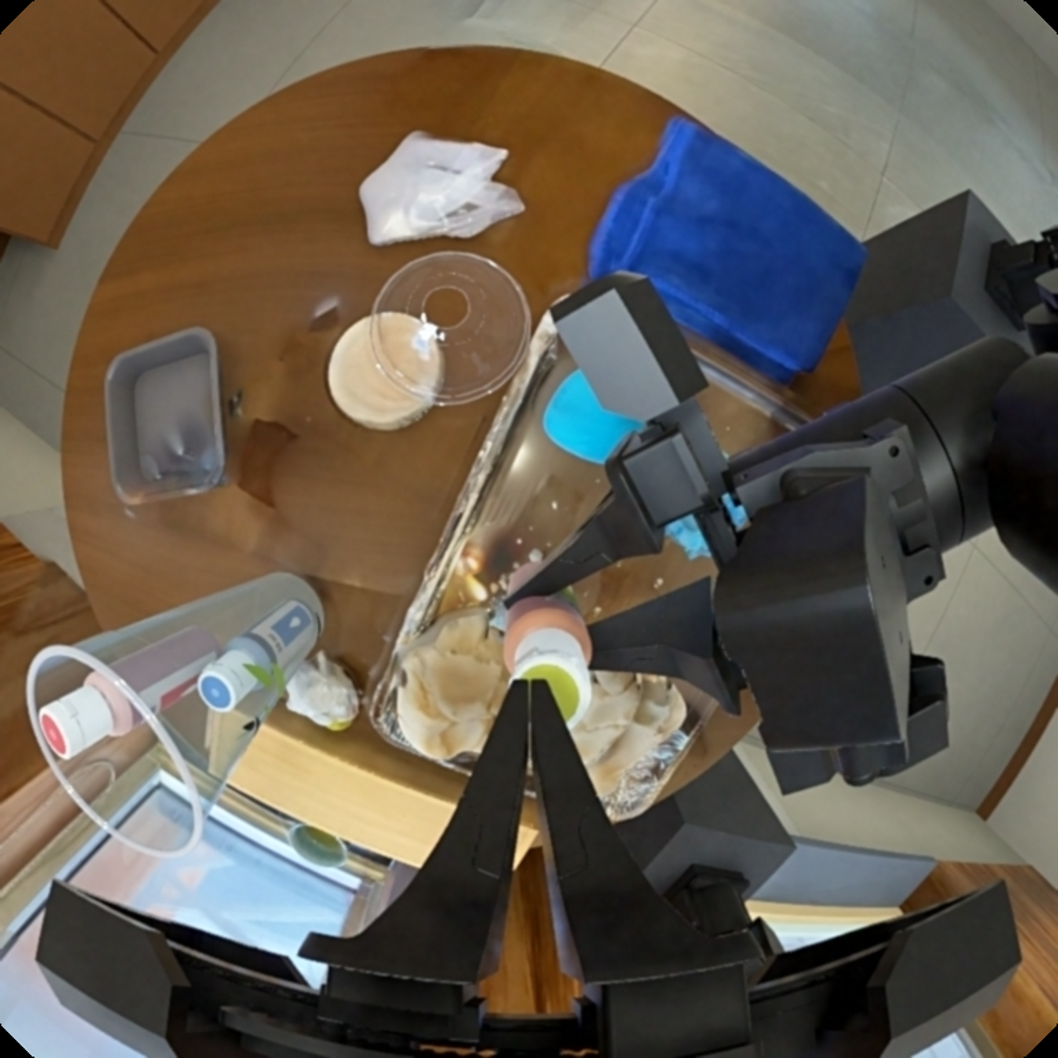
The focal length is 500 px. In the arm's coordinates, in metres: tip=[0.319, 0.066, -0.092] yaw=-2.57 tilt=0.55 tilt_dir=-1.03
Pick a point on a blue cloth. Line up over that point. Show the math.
Blue cloth: pixel (741, 265)
Going straight down, the gripper lands at: (528, 675)
Offset right in the picture ≈ 0.132 m
Offset up in the picture ≈ 0.173 m
Picture right, in the arm's axes = (cos(yaw), sin(yaw)) = (cos(-2.57), sin(-2.57)) = (-0.841, -0.541)
Picture up, in the arm's axes = (-sin(yaw), cos(yaw)) = (0.541, -0.841)
Move = offset right × picture right + offset up × picture up = 0.132 × (-0.841, -0.541) + 0.173 × (0.541, -0.841) = (-0.017, -0.217) m
Goal = tip + move = (0.319, 0.066) + (-0.017, -0.217) = (0.302, -0.151) m
Distance to move = √((-0.017)² + (-0.217)²) = 0.218 m
Lined up before moving (within 0.02 m)? 0.218 ≥ 0.02, so no
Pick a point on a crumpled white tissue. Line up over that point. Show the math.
Crumpled white tissue: pixel (329, 688)
Going straight down, the gripper lands at: (528, 675)
Offset right in the picture ≈ -0.120 m
Offset up in the picture ≈ -0.085 m
Picture right, in the arm's axes = (cos(yaw), sin(yaw)) = (cos(-2.57), sin(-2.57)) = (-0.841, -0.541)
Picture up, in the arm's axes = (-sin(yaw), cos(yaw)) = (0.541, -0.841)
Move = offset right × picture right + offset up × picture up = -0.120 × (-0.841, -0.541) + (-0.085) × (0.541, -0.841) = (0.055, 0.136) m
Goal = tip + move = (0.319, 0.066) + (0.055, 0.136) = (0.374, 0.202) m
Distance to move = √(0.055² + 0.136²) = 0.147 m
Lined up before moving (within 0.02 m)? 0.147 ≥ 0.02, so no
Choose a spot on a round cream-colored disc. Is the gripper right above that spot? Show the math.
Round cream-colored disc: pixel (374, 404)
Going straight down, the gripper lands at: (528, 675)
Offset right in the picture ≈ -0.086 m
Offset up in the picture ≈ 0.085 m
Picture right, in the arm's axes = (cos(yaw), sin(yaw)) = (cos(-2.57), sin(-2.57)) = (-0.841, -0.541)
Picture up, in the arm's axes = (-sin(yaw), cos(yaw)) = (0.541, -0.841)
Move = offset right × picture right + offset up × picture up = -0.086 × (-0.841, -0.541) + 0.085 × (0.541, -0.841) = (0.118, -0.025) m
Goal = tip + move = (0.319, 0.066) + (0.118, -0.025) = (0.437, 0.041) m
Distance to move = √(0.118² + (-0.025)²) = 0.121 m
Lined up (within 0.02 m)? 0.121 ≥ 0.02, so no
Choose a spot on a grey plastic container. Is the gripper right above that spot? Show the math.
Grey plastic container: pixel (152, 453)
Going straight down, the gripper lands at: (528, 675)
Offset right in the picture ≈ -0.259 m
Offset up in the picture ≈ 0.065 m
Picture right, in the arm's axes = (cos(yaw), sin(yaw)) = (cos(-2.57), sin(-2.57)) = (-0.841, -0.541)
Picture up, in the arm's axes = (-sin(yaw), cos(yaw)) = (0.541, -0.841)
Move = offset right × picture right + offset up × picture up = -0.259 × (-0.841, -0.541) + 0.065 × (0.541, -0.841) = (0.253, 0.085) m
Goal = tip + move = (0.319, 0.066) + (0.253, 0.085) = (0.572, 0.151) m
Distance to move = √(0.253² + 0.085²) = 0.267 m
Lined up (within 0.02 m)? 0.267 ≥ 0.02, so no
